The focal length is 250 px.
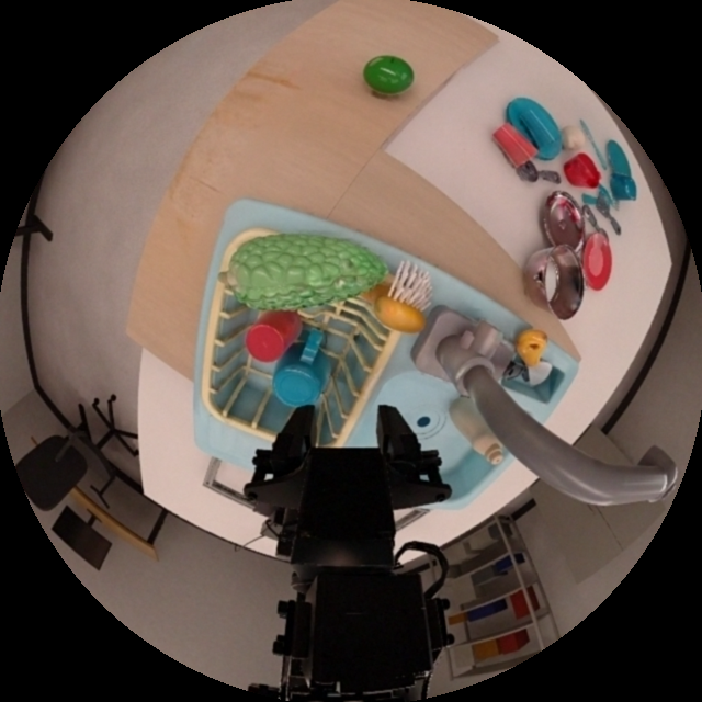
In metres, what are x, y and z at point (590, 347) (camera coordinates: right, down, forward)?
(0.471, -0.008, 0.318)

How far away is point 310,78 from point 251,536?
3.360ft

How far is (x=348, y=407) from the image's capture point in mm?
226

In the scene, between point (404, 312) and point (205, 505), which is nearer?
point (404, 312)

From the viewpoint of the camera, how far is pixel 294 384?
21.1 centimetres

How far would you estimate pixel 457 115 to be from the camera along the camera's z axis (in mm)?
187

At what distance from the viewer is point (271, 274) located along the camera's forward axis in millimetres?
116

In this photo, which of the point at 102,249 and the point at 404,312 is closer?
the point at 404,312

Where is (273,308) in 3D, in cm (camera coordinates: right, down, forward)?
(-4.4, -2.4, 13.2)

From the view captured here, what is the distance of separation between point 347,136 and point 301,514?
324 mm

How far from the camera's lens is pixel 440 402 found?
0.923 ft

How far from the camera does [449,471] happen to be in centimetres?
33.0

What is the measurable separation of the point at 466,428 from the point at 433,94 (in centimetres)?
41.6

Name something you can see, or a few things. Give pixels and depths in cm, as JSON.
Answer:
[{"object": "red cup", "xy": [278, 336], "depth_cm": 18.0}, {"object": "blue cup", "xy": [296, 382], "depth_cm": 21.0}, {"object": "green bitter melon", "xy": [303, 260], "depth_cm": 11.5}, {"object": "orange-brown brush", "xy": [381, 296], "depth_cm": 13.8}, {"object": "yellow handled white utensil", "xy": [527, 349], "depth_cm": 16.9}, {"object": "beige drying rack", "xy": [382, 360], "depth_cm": 18.3}]

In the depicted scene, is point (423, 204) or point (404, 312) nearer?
point (404, 312)

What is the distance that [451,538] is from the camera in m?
0.578

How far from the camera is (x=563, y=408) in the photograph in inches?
14.71

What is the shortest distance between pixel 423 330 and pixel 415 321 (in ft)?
0.108
